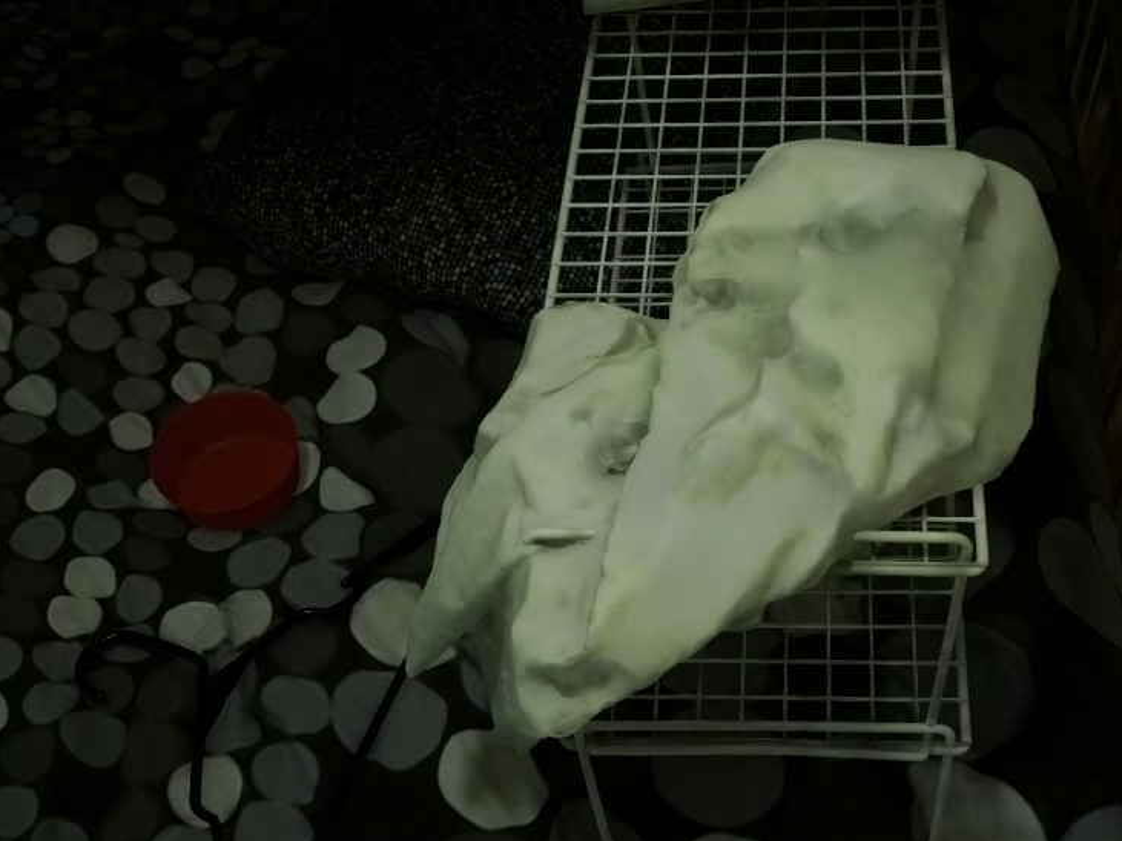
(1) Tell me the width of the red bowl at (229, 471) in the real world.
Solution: Maybe 11.9 centimetres.
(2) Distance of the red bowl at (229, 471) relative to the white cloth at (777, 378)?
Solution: Just about 67.1 centimetres.
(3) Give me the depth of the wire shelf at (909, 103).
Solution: 125.5 centimetres or so.
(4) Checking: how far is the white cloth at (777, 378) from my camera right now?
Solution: Close to 80.2 centimetres.
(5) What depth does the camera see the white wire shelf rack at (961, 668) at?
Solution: Maybe 98.7 centimetres.
